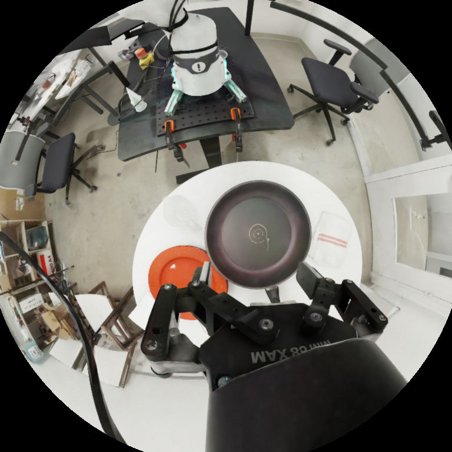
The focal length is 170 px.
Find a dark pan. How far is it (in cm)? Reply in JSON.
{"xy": [258, 212], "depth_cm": 49.7}
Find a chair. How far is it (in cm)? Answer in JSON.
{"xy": [115, 373], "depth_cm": 61.7}
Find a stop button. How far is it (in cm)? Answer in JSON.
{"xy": [145, 60], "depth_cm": 38.1}
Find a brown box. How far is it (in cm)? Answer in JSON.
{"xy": [59, 308], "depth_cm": 75.4}
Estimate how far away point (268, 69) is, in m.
0.421
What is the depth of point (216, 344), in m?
0.061
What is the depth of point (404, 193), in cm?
75.3
